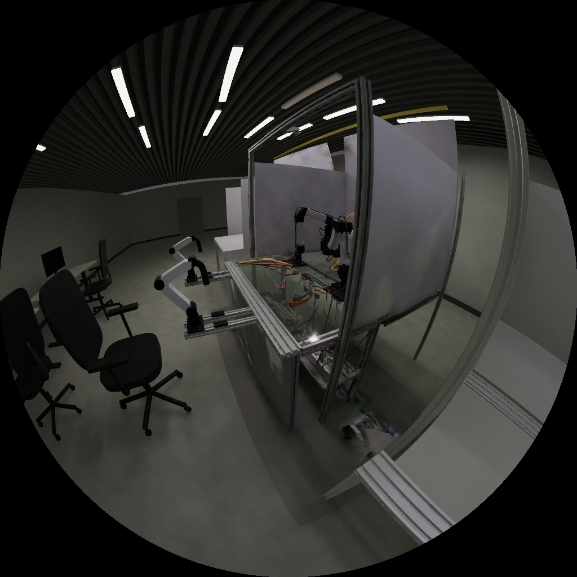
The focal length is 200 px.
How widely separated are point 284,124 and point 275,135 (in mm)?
170

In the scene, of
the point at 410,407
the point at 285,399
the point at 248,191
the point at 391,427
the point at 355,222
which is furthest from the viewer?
the point at 248,191

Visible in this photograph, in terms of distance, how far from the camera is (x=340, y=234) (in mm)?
1089

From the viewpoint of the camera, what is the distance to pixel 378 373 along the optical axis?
1.464 metres

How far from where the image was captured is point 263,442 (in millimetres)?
971

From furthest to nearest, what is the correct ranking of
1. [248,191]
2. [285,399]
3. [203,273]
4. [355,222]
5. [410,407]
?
[248,191], [410,407], [285,399], [203,273], [355,222]

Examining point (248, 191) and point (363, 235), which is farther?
point (248, 191)

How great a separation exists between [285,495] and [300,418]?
0.548 metres

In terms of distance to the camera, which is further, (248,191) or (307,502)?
(248,191)

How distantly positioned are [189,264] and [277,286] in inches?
23.26

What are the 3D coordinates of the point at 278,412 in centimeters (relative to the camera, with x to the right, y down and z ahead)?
(-6.5, 81.8, 113.5)

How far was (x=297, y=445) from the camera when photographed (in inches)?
37.51

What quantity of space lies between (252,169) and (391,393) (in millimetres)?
2137

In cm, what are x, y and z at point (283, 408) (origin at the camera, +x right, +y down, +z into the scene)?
(-3.1, 69.5, 100.8)

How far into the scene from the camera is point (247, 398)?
128.7 cm

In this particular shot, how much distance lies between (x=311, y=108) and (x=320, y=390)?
1722mm

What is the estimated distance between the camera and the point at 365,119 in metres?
0.420

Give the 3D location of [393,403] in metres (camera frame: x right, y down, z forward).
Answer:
(0.777, 0.857, 1.168)

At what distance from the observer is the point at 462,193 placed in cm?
89.9

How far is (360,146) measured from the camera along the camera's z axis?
0.480 m

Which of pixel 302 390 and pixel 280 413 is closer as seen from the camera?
pixel 280 413

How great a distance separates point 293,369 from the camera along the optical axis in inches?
29.72

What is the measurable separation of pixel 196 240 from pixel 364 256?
1092mm
